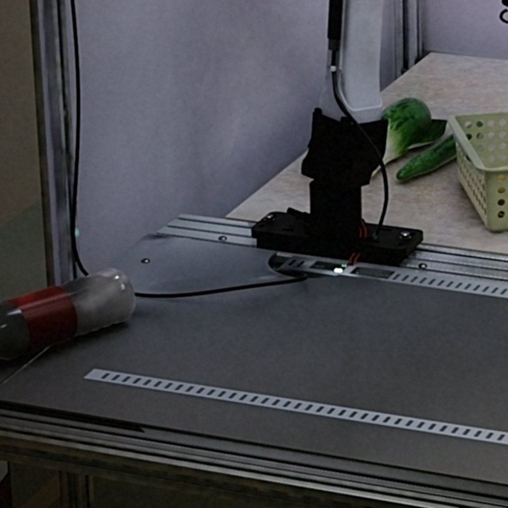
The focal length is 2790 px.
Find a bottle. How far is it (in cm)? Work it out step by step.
Pixel: (18, 317)
Edges: (42, 289), (59, 343)
Apparent span = sqrt((59 - 42)**2 + (343 - 289)**2) = 57 px
True span ~ 6.2 cm
Depth = focal length * true span / apparent span = 2790 * 6.2 / 57 = 303.5 cm
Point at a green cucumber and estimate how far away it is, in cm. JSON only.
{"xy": [425, 166], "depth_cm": 356.6}
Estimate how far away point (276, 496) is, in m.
2.780
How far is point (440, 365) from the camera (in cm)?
300.9
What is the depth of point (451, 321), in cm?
312.2
